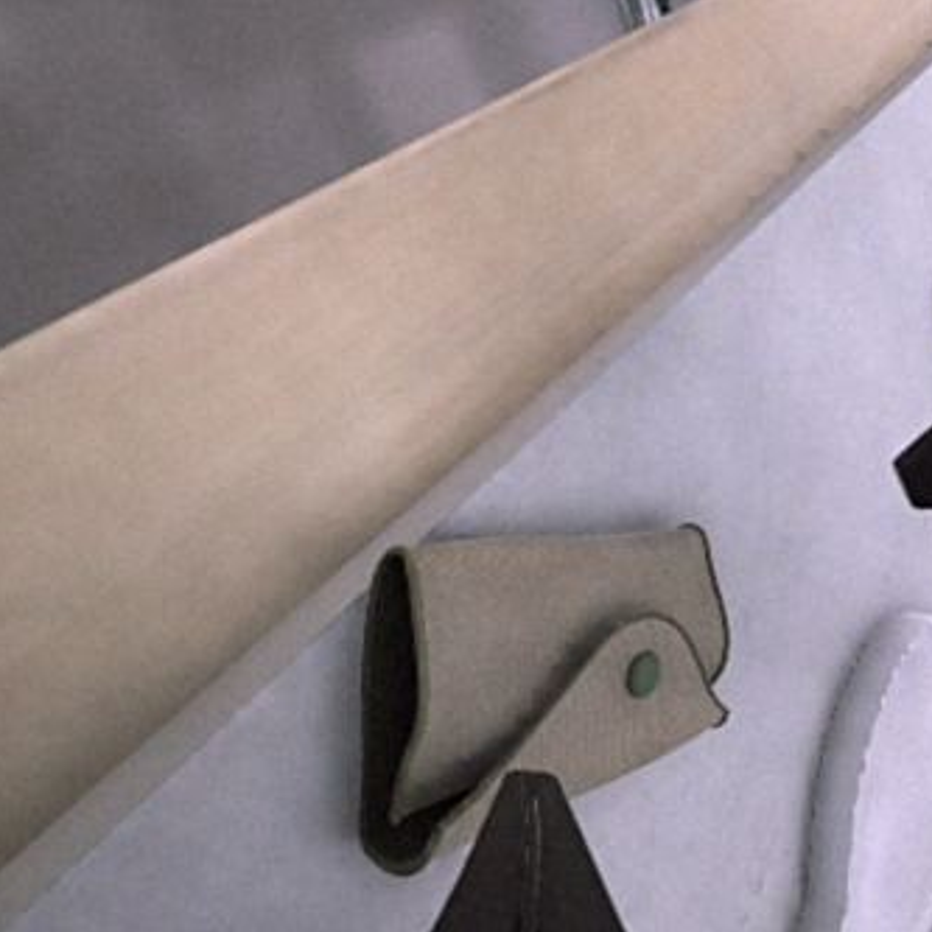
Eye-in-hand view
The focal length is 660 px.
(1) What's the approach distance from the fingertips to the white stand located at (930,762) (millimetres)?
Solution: 202
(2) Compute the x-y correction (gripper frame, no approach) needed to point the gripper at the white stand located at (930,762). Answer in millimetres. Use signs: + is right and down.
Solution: (206, 176)
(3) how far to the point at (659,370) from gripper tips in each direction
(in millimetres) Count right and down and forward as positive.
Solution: (42, -37, 134)
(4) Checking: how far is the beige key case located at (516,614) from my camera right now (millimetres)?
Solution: 141
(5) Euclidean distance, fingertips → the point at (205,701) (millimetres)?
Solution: 81
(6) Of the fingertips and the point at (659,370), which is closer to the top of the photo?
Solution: the point at (659,370)
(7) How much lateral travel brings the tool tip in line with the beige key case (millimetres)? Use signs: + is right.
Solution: -2
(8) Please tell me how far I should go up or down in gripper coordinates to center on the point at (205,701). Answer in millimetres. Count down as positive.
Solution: 16
